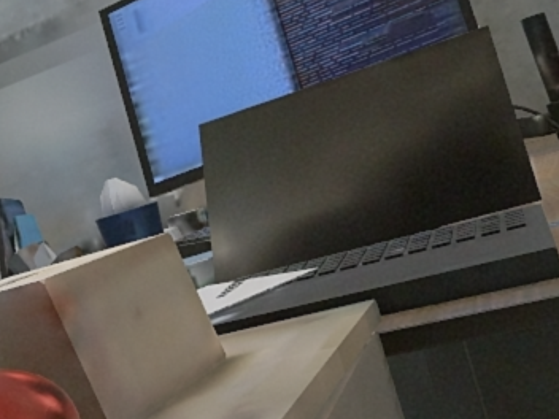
Does the point at <7, 208> or the laptop at <358, 170> sit farther from the camera?
[A] the point at <7, 208> [B] the laptop at <358, 170>
=> [A]
Does the paper at <258, 284> or the tissue at <131, 196> sit farther from the camera?
[A] the paper [B] the tissue
=> [B]
Does the point at <364, 270> or the point at <505, 351> sit farther from the camera?
[A] the point at <505, 351> [B] the point at <364, 270>
=> [A]
